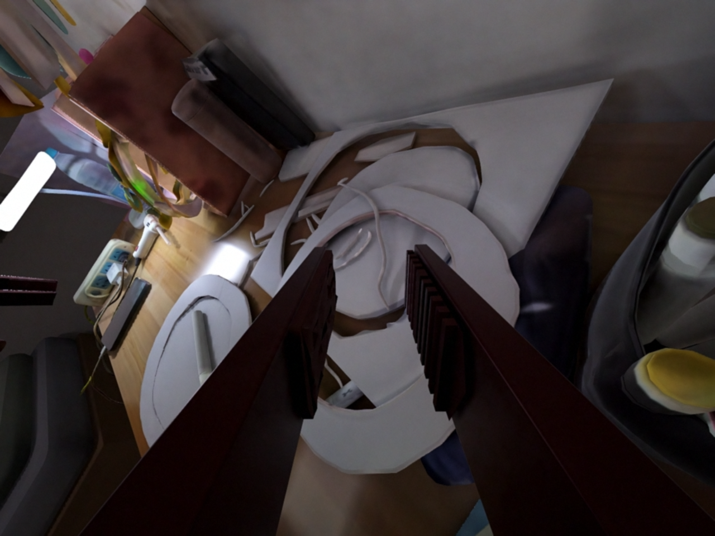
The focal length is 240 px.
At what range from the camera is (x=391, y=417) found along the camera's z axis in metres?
0.179

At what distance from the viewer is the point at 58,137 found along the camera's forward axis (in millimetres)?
590

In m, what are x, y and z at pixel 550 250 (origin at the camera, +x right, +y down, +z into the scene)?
(0.126, -0.011, 0.160)

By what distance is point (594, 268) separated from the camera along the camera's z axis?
0.190 meters

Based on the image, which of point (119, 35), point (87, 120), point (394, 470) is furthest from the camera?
point (87, 120)

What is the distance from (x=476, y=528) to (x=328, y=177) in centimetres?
41.1

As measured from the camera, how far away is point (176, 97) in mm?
356

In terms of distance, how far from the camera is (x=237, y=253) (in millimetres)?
439

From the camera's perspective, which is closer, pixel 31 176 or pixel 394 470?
pixel 394 470

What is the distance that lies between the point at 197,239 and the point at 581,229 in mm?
623

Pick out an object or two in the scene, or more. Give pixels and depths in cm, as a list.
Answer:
- white sheet (535,128): 19.4 cm
- cream power strip (98,293): 65.1 cm
- black phone (112,331): 55.5 cm
- marker (203,362): 35.3 cm

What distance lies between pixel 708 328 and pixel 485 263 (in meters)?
0.100

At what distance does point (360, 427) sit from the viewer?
19.0 centimetres

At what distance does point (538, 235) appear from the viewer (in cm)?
16.9

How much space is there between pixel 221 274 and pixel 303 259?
0.708 feet

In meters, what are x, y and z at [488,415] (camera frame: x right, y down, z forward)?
(0.017, 0.020, 0.033)

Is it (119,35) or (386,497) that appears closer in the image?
(386,497)

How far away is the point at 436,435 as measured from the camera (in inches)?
6.22
